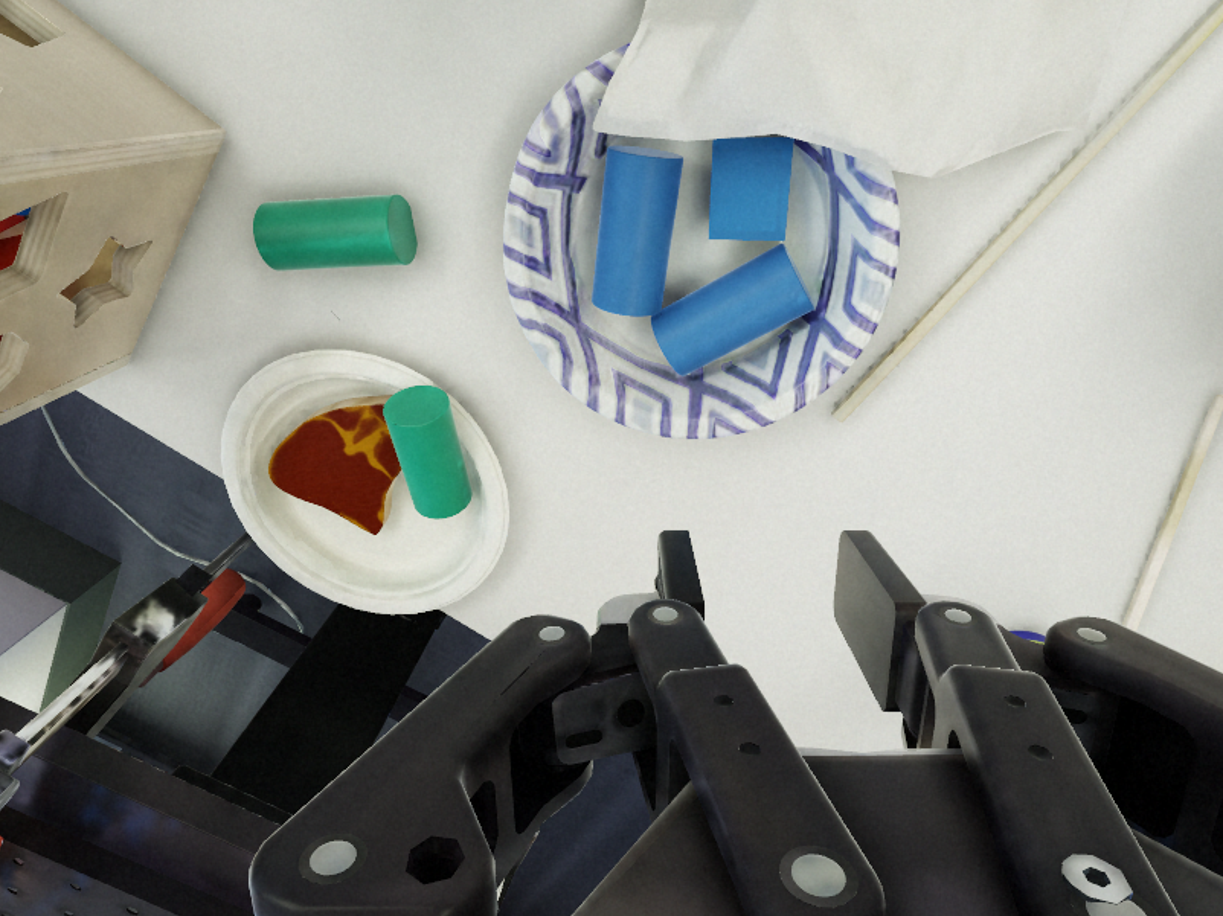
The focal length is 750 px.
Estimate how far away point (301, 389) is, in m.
0.365
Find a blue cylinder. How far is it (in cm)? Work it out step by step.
Position in the image: (639, 230)
Endpoints: (622, 315), (646, 147)
Span in pixels = √((646 - 622)² + (315 - 147)²) = 170 px
Real span ≈ 6.3 cm
Depth = focal length × real span / span in pixels = 750 × 6.3 / 170 = 27.8 cm
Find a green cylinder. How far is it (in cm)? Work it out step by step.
Position in the image: (305, 243)
Endpoints: (254, 238), (414, 228)
Span in pixels = √((414 - 254)² + (238 - 228)²) = 160 px
Real span ≈ 6.5 cm
Depth = focal length × real span / span in pixels = 750 × 6.5 / 160 = 30.5 cm
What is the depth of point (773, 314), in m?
0.293
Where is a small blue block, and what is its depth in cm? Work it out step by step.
Position in the image: (761, 180)
Endpoints: (748, 240), (753, 137)
Span in pixels = √((753 - 748)² + (240 - 137)²) = 103 px
Real span ≈ 3.7 cm
Depth = focal length × real span / span in pixels = 750 × 3.7 / 103 = 26.9 cm
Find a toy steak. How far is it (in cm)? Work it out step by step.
Position in the image: (357, 448)
Endpoints: (299, 425), (399, 473)
Span in pixels = √((399 - 299)² + (473 - 425)²) = 111 px
Real span ≈ 5.3 cm
Depth = focal length × real span / span in pixels = 750 × 5.3 / 111 = 35.8 cm
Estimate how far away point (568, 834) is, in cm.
167.7
